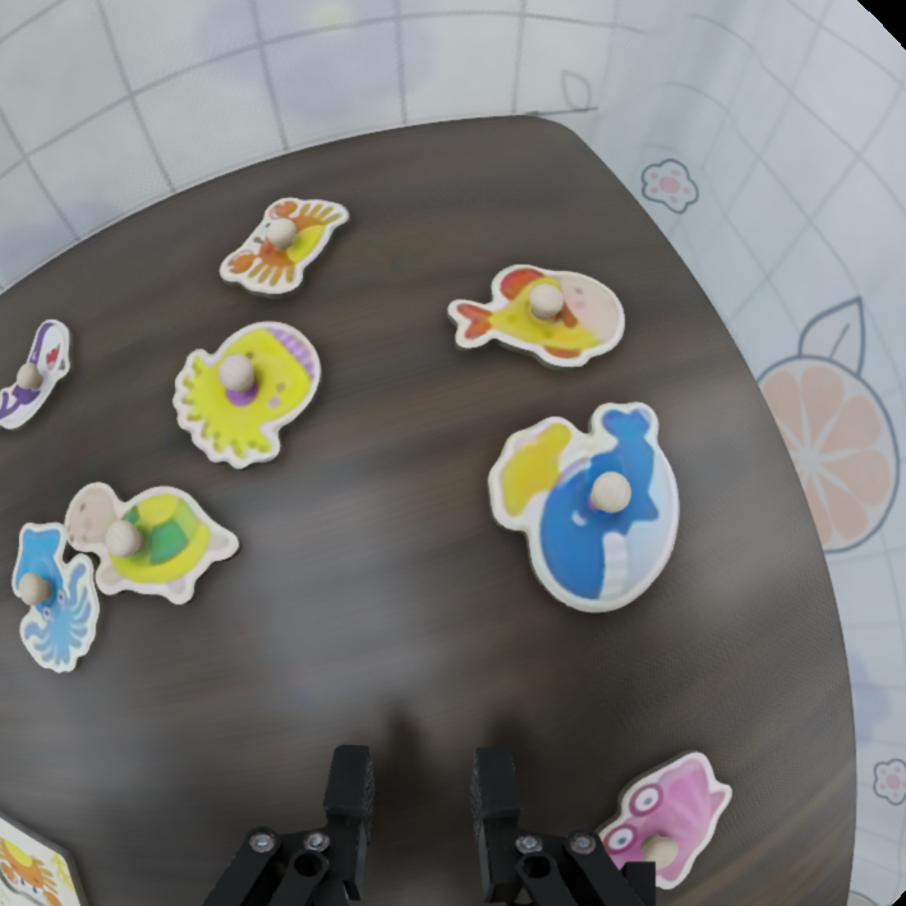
* **pixel (x=111, y=401) horizontal offset from tool tip (mm; count right as positive):** -130
* **gripper tip distance to pixel (x=631, y=631) (mm):** 83
* **fingertip-to-pixel (x=387, y=76) distance (mm):** 294
